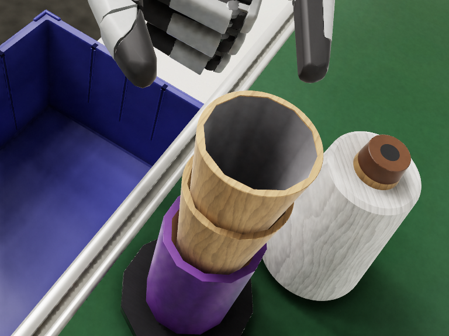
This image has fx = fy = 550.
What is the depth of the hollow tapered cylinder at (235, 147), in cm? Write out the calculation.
Physical span ≈ 5.0 cm
Opposite edges: (201, 114), (293, 202)
Span in pixels = √((293 - 201)² + (202 - 114)²) = 127 px
Distance = focal length × physical span / span in pixels = 550 × 5.0 / 127 = 21.7 cm
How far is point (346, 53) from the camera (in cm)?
52.6
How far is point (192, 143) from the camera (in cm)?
43.2
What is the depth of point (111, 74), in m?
0.557
